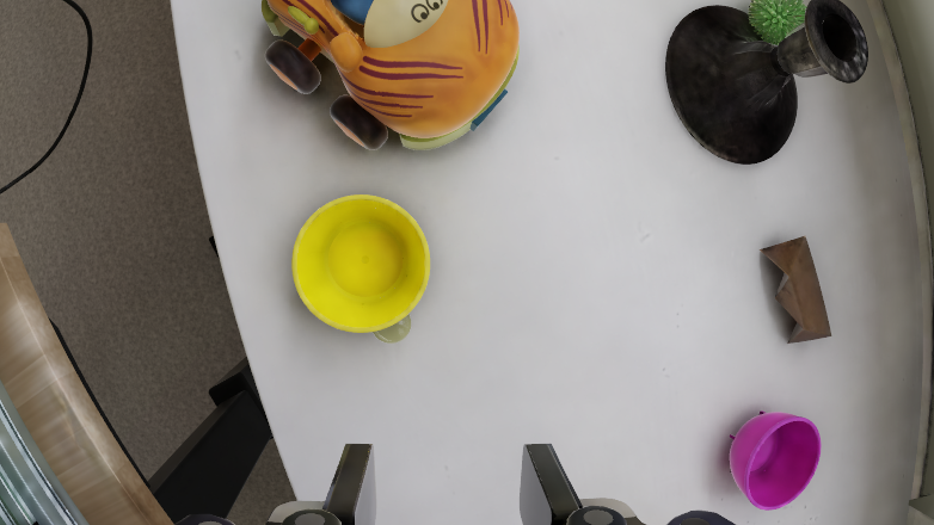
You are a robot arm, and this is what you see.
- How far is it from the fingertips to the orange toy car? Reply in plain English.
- Distance is 18.3 cm.
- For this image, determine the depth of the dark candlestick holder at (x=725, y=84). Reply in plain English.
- 23.9 cm from the camera.
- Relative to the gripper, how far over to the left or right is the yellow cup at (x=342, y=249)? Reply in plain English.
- That's 4.9 cm left.
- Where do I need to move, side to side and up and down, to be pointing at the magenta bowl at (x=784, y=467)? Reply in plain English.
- Adjust 21.5 cm right and 8.2 cm down.
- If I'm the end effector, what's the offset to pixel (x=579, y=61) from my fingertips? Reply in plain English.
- About 7.0 cm right, 14.9 cm up and 13.6 cm forward.
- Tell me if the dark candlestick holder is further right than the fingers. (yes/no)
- Yes.
